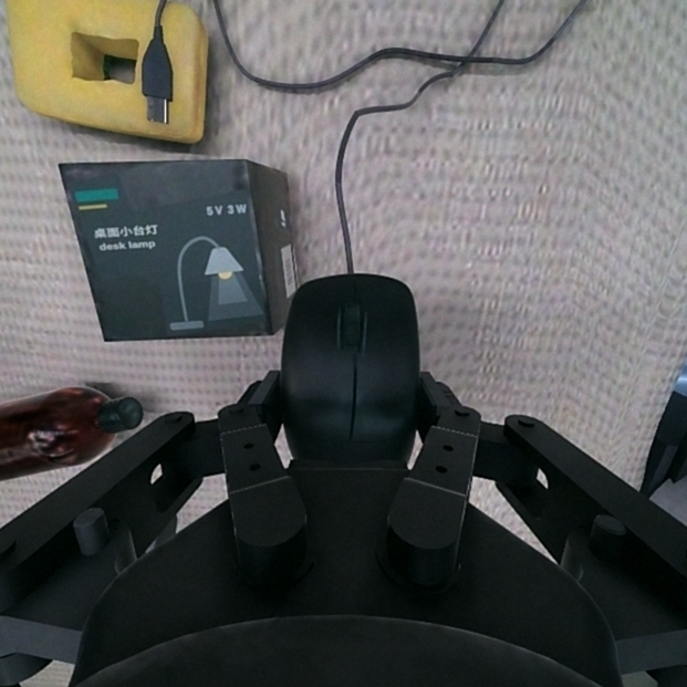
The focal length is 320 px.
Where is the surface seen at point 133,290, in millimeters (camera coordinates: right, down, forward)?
(-128, -33, 201)

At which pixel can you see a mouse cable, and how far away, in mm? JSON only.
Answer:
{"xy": [490, 22], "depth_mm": 205}

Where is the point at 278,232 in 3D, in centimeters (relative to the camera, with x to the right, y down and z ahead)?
(-4.3, -7.4, 21.7)

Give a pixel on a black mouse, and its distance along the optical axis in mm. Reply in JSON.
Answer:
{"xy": [363, 339], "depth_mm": 126}

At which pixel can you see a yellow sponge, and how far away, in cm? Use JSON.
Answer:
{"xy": [97, 31], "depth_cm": 19.4}

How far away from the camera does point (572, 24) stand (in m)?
0.207

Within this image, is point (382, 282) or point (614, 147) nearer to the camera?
point (382, 282)

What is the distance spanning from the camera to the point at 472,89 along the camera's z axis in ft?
0.720

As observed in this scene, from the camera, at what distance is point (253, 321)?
203 mm

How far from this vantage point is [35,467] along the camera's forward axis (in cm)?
25.2

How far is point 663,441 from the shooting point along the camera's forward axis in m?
0.297

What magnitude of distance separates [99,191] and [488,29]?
0.256m

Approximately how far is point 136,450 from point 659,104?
352 millimetres

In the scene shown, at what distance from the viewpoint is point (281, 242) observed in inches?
8.77

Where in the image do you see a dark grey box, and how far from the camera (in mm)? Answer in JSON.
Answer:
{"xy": [221, 216], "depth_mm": 185}

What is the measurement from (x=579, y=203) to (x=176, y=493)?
30.1 centimetres

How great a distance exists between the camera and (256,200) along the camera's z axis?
7.33 inches

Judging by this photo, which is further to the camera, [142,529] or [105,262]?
[105,262]

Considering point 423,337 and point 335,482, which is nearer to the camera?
point 335,482

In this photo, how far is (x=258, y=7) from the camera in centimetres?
21.3

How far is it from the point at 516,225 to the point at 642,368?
166mm
